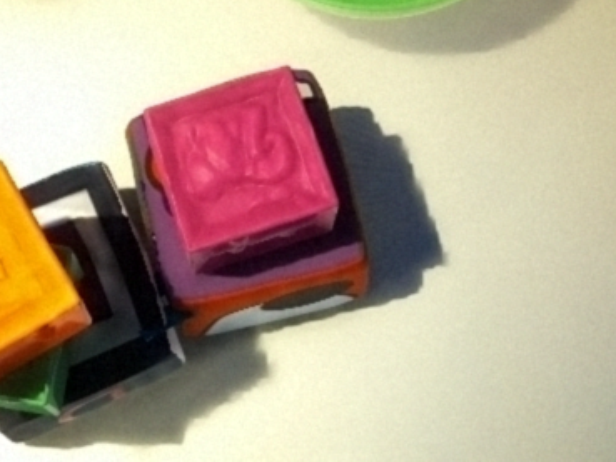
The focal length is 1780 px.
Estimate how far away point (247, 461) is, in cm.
71.8
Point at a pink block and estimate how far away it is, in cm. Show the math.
Location: (249, 142)
Edges: (165, 193), (318, 143)
Size in pixels = √((318 - 165)² + (193 - 143)²) = 161 px
Physical size ≈ 5.5 cm
Distance = focal length × physical size / size in pixels = 1780 × 5.5 / 161 = 60.8 cm
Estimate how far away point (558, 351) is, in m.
0.728
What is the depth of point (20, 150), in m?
0.744
